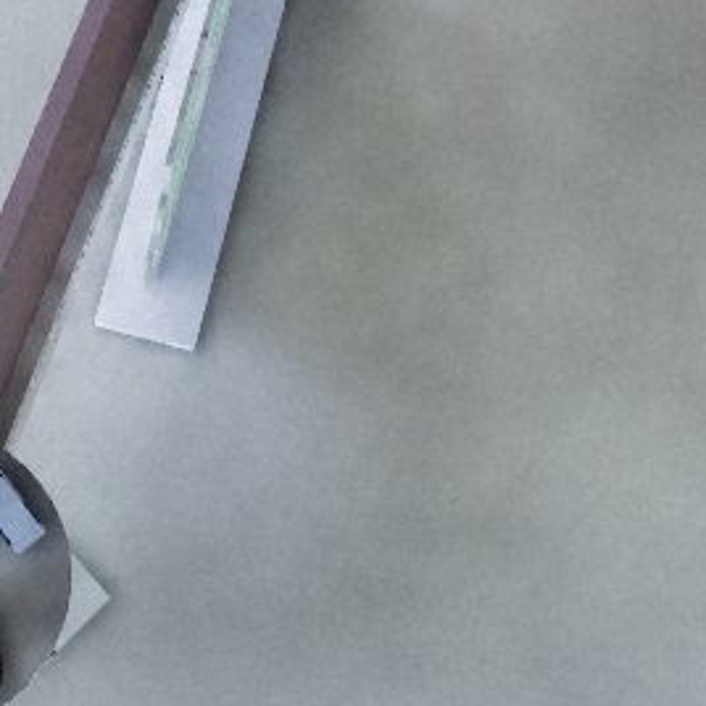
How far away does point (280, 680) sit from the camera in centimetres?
103.3

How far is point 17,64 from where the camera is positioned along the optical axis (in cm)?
110.1

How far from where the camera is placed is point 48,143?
2.508ft

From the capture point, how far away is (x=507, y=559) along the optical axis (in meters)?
1.080

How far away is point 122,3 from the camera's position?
32.70 inches

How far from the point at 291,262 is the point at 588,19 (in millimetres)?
335

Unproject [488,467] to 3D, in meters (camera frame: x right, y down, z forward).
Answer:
(0.102, 0.087, 1.092)

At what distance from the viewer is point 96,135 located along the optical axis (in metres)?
0.913

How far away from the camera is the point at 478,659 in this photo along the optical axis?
3.478 feet

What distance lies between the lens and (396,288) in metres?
1.112

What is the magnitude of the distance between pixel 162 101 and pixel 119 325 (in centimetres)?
18.9

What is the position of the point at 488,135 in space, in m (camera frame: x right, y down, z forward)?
(0.110, -0.179, 1.152)

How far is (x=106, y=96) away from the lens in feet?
2.945

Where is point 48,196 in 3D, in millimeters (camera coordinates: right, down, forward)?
(-182, -94, 811)
